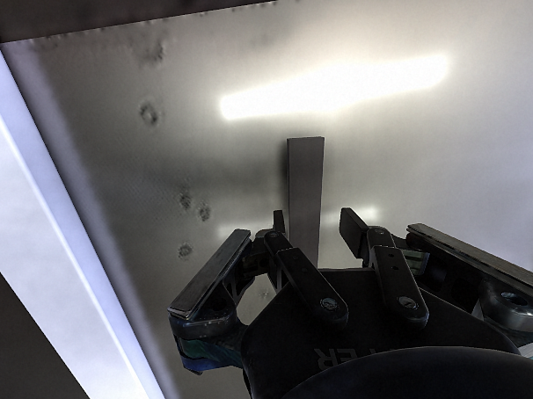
tool tip to the point at (239, 380), in tool frame
I need it in inches. -> 2.7 to the left, 9.9 down and 0.7 forward
Please estimate the fingertips' distance from the point at (329, 260). I need it in inches. Leave out the unit. -> 2.5
gripper axis vs the point at (240, 52): inside 2 inches? -> No
